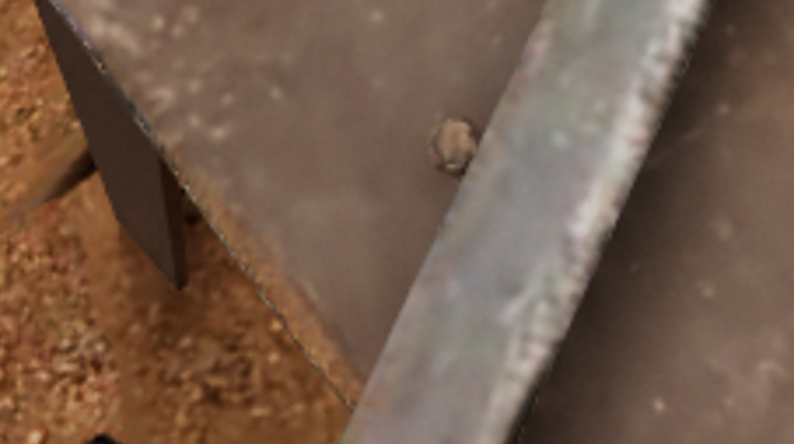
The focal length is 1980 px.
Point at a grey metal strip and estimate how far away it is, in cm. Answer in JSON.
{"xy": [554, 120], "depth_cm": 23.8}
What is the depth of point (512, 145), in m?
0.24
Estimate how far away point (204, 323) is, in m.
0.73
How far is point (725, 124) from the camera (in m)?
0.27
